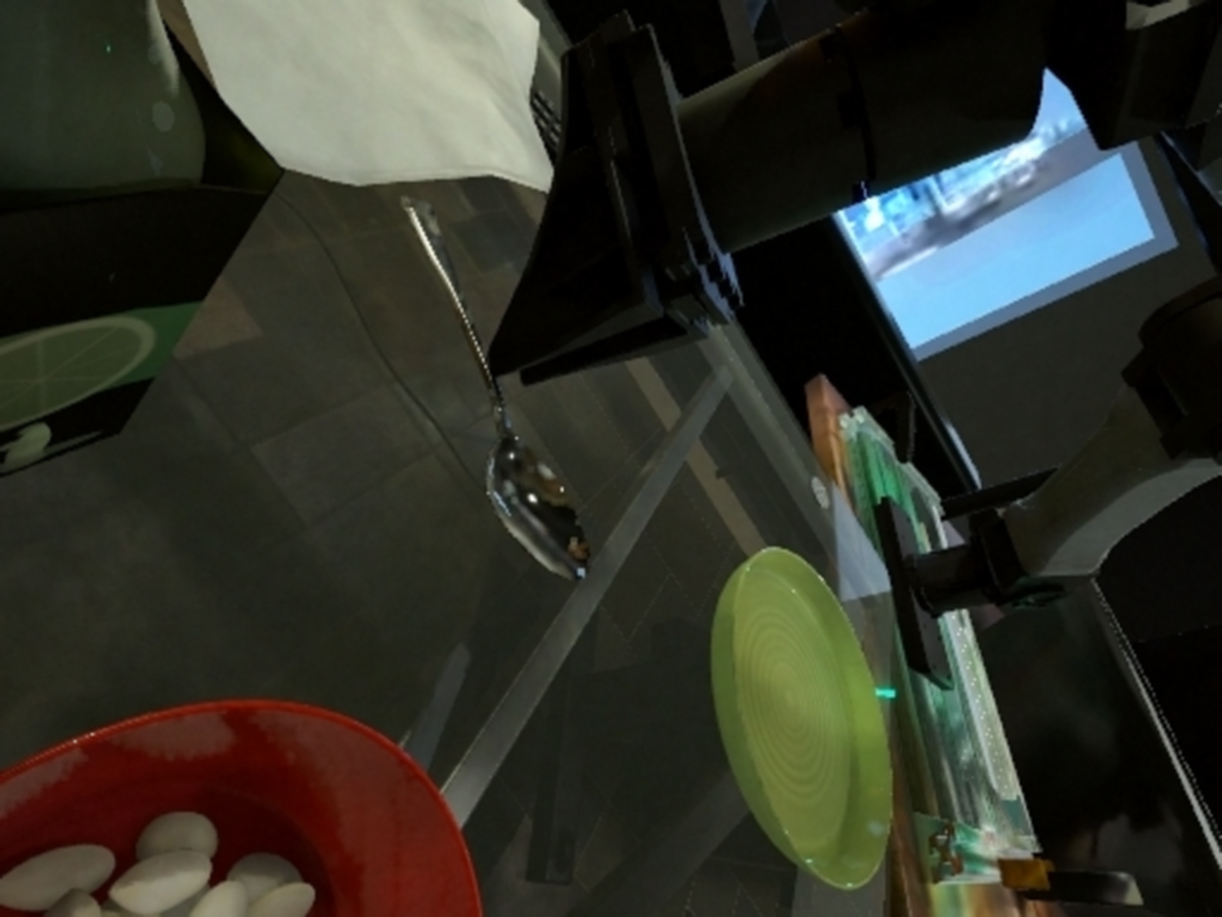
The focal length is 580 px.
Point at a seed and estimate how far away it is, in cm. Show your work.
Location: (192, 872)
Edge pixels: (149, 857), (173, 906)
Span in the image = √((173 - 149)² + (906 - 857)²) = 55 px
Physical span ≈ 1.2 cm
Depth = focal length · physical span / span in the image = 580 · 1.2 / 55 = 12.7 cm
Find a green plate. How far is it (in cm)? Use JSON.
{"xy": [800, 758], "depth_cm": 34.6}
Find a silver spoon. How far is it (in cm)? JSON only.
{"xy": [538, 526], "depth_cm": 25.2}
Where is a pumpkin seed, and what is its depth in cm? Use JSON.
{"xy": [51, 879], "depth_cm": 11.8}
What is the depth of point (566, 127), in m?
0.211
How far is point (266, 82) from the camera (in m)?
0.235
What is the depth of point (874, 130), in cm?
18.3
